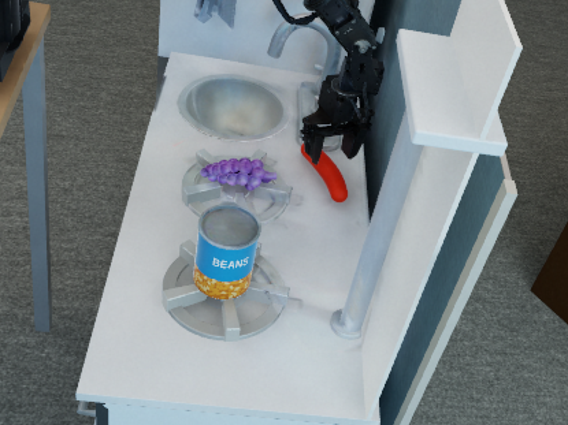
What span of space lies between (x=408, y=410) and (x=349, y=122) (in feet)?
1.23

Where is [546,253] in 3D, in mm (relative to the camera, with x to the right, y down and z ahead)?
(600, 94, 1712)

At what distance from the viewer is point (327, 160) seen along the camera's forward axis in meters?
0.99

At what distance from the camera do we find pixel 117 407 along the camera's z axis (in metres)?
0.73

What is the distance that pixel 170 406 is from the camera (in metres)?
0.73

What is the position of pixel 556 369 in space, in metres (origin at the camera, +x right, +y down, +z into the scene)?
(0.533, 0.308, 1.467)

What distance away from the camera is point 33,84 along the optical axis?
102.1 centimetres

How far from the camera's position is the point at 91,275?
147.4 cm

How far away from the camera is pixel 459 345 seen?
1478 millimetres

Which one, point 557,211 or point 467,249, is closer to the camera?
point 467,249

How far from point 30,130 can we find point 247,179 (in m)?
0.35

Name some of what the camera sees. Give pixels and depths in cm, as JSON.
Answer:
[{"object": "red sausage", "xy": [325, 171], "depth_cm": 97.9}, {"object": "purple grapes", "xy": [227, 174], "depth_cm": 93.1}, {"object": "tin can", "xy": [214, 273], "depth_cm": 77.5}]

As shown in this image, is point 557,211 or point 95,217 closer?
point 95,217

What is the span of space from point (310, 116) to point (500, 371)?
2.535 ft

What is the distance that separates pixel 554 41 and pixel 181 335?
209.9 centimetres

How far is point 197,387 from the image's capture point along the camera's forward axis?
0.74 m

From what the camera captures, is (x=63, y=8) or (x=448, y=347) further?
(x=63, y=8)

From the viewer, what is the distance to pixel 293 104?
3.651 feet
